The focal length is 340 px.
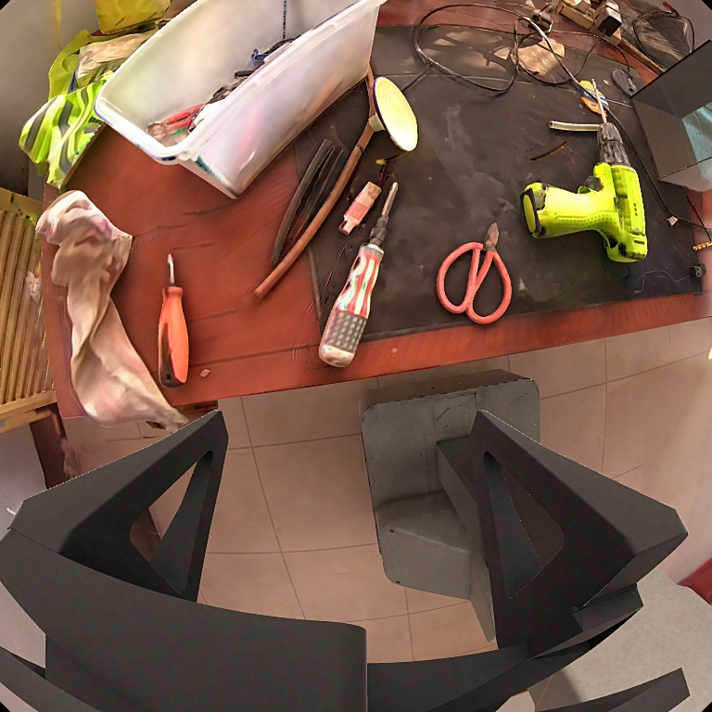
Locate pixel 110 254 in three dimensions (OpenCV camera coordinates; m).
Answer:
(-0.260, -0.108, 0.286)

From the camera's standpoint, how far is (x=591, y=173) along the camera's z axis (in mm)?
321

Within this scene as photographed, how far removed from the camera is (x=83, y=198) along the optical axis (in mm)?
245

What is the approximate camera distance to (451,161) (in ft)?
1.050

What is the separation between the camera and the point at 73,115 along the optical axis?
26.2 centimetres

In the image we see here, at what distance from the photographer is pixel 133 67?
17.2cm

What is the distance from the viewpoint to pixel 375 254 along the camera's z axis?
310 millimetres

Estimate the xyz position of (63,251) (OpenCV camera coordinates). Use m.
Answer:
(-0.330, -0.118, 0.273)

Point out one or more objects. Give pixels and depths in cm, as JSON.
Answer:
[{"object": "orange handled screwdriver", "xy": [178, 360], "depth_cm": 30.9}, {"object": "cloth rag", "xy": [103, 393], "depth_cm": 32.9}, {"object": "striped screwdriver", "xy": [351, 304], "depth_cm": 30.3}, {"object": "red scissors", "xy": [474, 282], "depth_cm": 32.7}, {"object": "green cordless drill", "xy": [596, 201], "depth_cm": 28.7}]

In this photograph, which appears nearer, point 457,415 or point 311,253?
point 311,253

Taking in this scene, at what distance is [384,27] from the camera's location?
0.975ft

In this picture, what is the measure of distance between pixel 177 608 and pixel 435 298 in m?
0.332

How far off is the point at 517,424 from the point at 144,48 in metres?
1.026

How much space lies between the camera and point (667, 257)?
33.2cm

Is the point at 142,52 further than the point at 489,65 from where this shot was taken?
No

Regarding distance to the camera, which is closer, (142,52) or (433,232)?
(142,52)

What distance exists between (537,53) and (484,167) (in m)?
0.251

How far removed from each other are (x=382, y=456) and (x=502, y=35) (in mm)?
911
